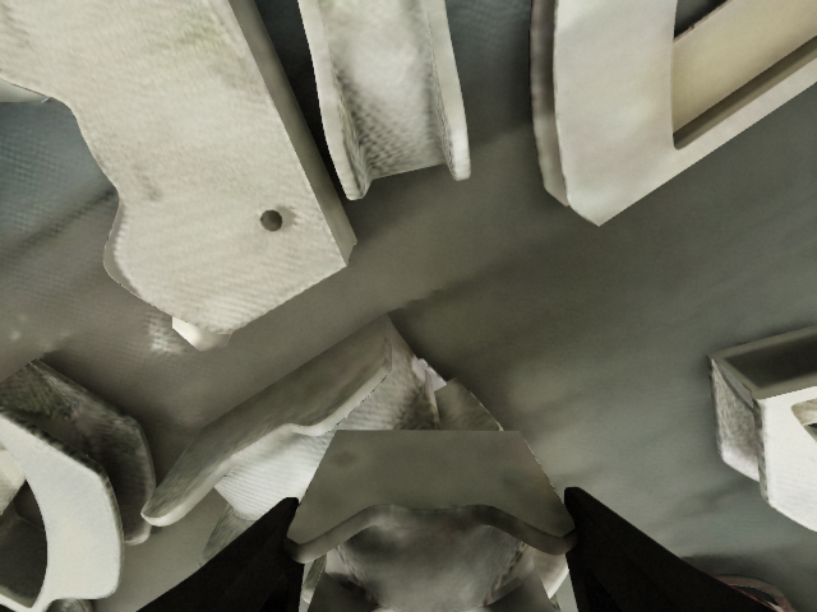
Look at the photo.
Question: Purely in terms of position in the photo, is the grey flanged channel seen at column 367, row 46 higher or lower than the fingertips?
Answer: In the photo, the grey flanged channel seen at column 367, row 46 appears higher than the fingertips.

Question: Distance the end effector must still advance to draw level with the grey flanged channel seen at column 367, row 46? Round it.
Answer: That'd be 4 cm.

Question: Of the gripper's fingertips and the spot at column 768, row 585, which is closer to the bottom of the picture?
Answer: The spot at column 768, row 585 is closer to the bottom edge than the gripper's fingertips.

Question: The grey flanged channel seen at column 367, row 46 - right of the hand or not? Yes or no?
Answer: No.

